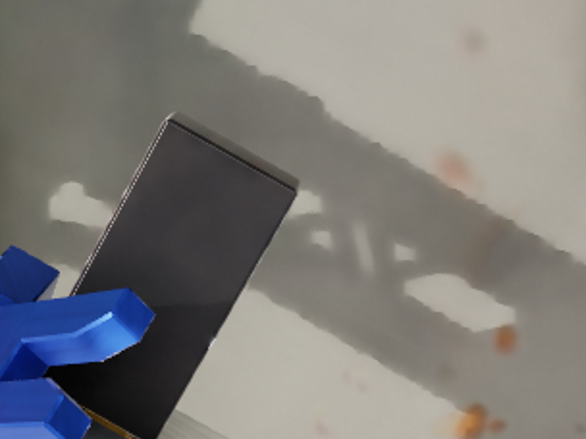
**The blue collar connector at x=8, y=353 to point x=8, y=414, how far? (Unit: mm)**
10

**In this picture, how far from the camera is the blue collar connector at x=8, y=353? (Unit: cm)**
13

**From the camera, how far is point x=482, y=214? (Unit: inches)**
9

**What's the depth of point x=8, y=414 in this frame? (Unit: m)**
0.13

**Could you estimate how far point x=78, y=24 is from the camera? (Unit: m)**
0.22

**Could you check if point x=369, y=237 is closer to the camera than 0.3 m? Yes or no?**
yes

